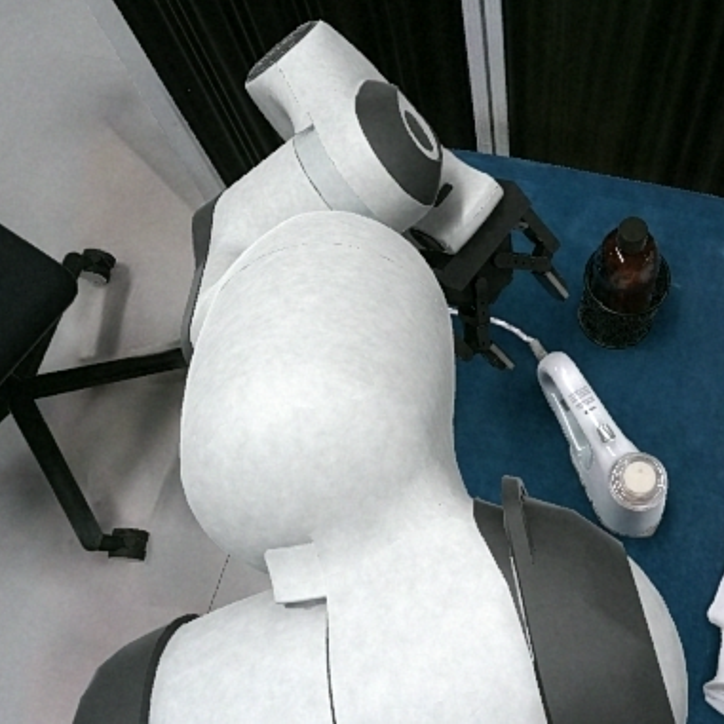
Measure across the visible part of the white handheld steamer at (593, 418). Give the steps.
Actual span ≈ 21.1 cm
Edges: (560, 351), (651, 534)
Span in the image = √((651 - 560)² + (534 - 351)²) = 204 px
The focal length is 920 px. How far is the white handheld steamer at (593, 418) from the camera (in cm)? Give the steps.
Depth = focal length × actual span / span in the image = 920 × 21.1 / 204 = 95.2 cm
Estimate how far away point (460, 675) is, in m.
0.285
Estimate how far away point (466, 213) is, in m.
0.679
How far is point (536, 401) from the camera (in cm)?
101.7
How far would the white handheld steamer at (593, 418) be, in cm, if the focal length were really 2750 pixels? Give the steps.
Depth = focal length × actual span / span in the image = 2750 × 21.1 / 204 = 284.4 cm
